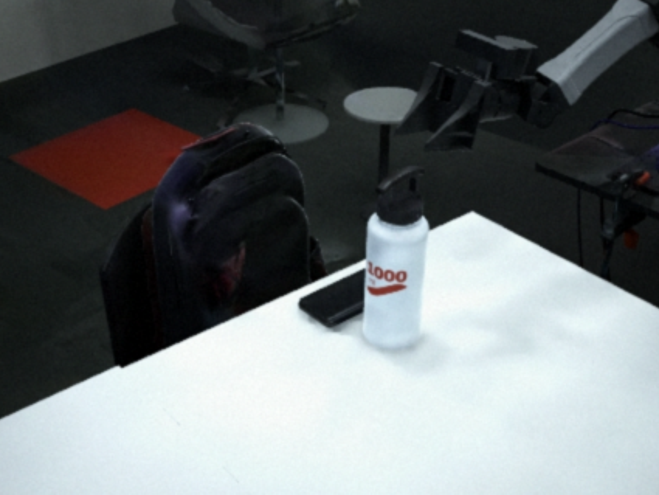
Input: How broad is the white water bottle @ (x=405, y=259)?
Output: Looks like 0.09 m.
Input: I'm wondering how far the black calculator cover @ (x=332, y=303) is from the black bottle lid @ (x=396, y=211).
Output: roughly 0.25 m
